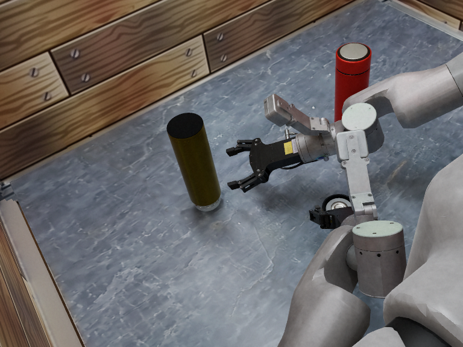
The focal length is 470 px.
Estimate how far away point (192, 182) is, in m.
0.889
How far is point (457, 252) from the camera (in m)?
0.320
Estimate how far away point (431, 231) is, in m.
0.349
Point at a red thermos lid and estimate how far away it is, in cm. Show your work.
Position in the image: (346, 53)
Edges: (335, 59), (371, 59)
Size in pixels = 371 - 335 = 36 px
True size ≈ 6.4 cm
Depth = focal length × true size / size in pixels = 470 × 6.4 / 36 = 83.6 cm
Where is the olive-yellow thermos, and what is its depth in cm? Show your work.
Position in the image: (188, 131)
Edges: (179, 167), (212, 156)
Size in pixels = √((212 - 179)² + (167 - 156)²) = 35 px
True size ≈ 6.3 cm
Depth = focal length × true size / size in pixels = 470 × 6.3 / 35 = 84.6 cm
